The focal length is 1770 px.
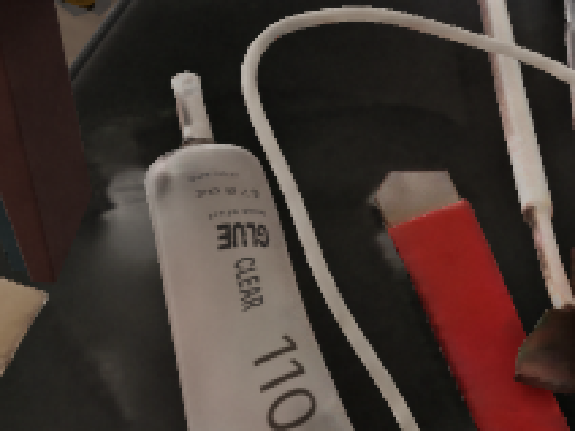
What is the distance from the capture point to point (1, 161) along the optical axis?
0.266 metres

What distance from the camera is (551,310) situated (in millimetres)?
469

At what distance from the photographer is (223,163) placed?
482 mm

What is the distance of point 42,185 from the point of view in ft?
0.898

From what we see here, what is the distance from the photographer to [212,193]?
47.6cm

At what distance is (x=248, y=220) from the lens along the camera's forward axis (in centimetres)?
47.6

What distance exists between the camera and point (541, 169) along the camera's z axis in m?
0.497

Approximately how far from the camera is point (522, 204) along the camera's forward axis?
1.619 ft
